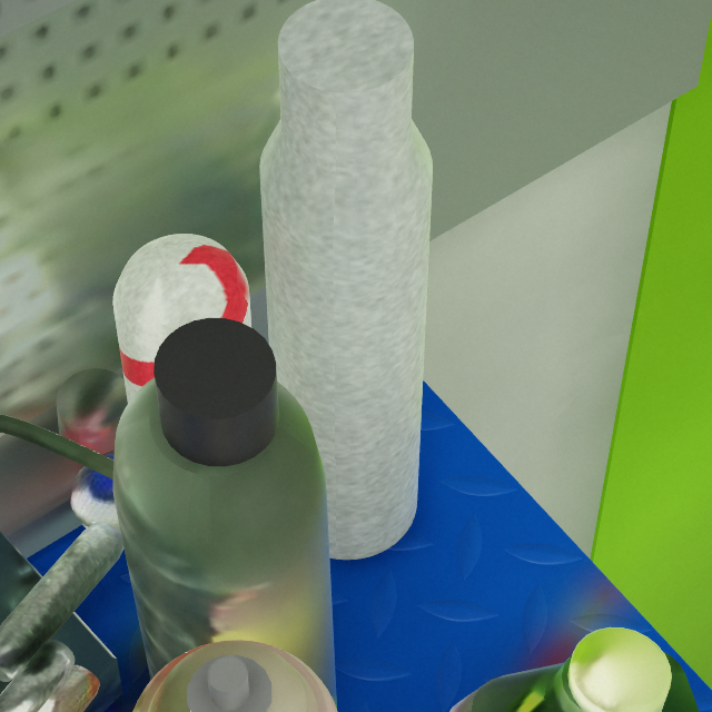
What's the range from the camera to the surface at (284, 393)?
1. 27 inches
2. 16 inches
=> 1. 27 inches
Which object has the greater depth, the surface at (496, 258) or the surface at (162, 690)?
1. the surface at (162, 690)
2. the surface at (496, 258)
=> 2. the surface at (496, 258)
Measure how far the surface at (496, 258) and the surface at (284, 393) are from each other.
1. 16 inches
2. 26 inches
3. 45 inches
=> 1. 16 inches
